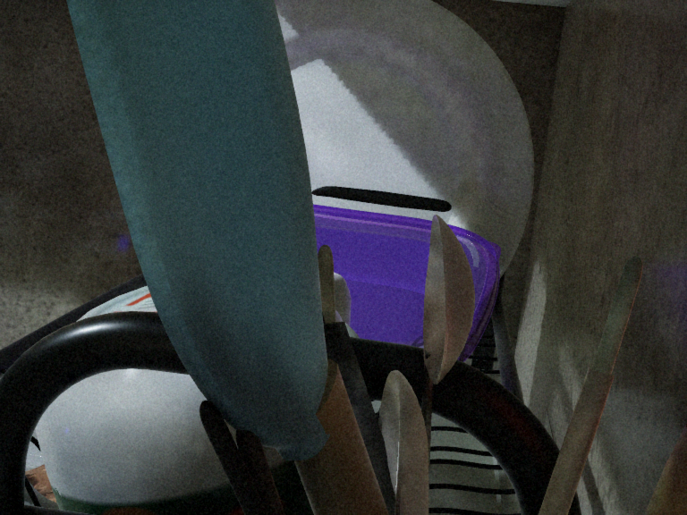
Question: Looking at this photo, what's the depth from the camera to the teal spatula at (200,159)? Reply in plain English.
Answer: That's 12.5 cm.

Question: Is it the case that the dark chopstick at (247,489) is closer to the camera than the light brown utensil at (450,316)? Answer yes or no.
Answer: yes

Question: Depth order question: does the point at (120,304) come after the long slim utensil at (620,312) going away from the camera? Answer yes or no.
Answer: yes

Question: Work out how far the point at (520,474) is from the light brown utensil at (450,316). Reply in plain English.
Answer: About 5.7 cm.

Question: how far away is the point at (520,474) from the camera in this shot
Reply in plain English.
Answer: Depth: 23.8 cm.

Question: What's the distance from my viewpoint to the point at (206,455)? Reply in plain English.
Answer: The point at (206,455) sits about 27.4 cm away.

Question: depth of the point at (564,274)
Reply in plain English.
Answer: Roughly 66.0 cm.

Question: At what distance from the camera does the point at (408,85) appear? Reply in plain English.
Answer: The point at (408,85) sits about 64.1 cm away.

